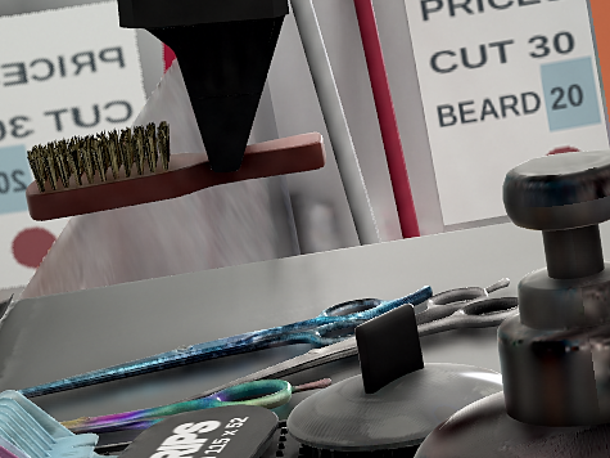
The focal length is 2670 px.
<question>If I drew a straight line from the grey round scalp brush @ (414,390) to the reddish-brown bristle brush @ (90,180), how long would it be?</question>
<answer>About 21 centimetres.</answer>
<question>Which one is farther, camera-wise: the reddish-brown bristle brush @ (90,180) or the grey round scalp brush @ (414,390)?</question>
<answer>The reddish-brown bristle brush.</answer>
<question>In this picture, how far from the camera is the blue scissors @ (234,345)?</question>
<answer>About 107 centimetres.</answer>
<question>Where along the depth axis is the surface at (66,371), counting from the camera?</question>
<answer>About 110 centimetres.</answer>
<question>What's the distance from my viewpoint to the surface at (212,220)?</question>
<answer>About 206 centimetres.</answer>
